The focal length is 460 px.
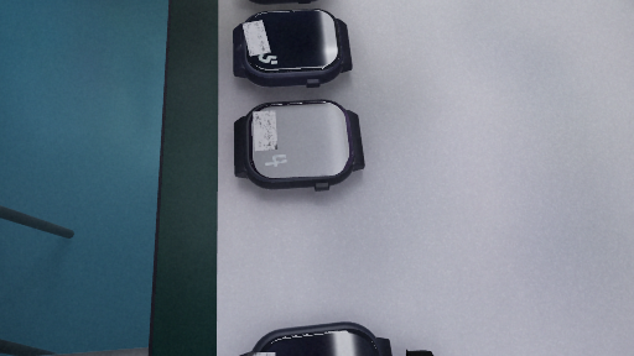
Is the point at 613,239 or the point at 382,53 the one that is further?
the point at 382,53

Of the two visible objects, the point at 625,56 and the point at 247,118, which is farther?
the point at 625,56

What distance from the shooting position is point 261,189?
0.203m

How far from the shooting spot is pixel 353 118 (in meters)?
0.207

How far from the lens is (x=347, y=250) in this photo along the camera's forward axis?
194mm

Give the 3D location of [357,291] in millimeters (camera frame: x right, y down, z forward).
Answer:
(16, 46, 187)

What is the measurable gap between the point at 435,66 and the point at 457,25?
1.19 inches

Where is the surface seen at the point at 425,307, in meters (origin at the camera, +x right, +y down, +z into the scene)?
(0.043, 0.052, 0.186)

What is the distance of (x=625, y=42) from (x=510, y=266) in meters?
0.143

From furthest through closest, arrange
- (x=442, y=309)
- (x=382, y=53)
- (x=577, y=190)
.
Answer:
(x=382, y=53) > (x=577, y=190) > (x=442, y=309)

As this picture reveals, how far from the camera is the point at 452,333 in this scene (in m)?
0.182

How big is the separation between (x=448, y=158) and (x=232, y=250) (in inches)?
4.14

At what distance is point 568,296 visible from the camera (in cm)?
18.9

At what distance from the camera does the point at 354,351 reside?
0.166 m

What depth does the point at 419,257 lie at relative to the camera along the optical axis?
0.194 metres

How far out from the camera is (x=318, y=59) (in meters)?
0.214

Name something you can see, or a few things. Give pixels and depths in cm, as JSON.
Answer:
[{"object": "black smartwatch", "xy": [331, 156], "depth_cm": 19.6}]

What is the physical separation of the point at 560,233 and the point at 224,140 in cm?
15.4
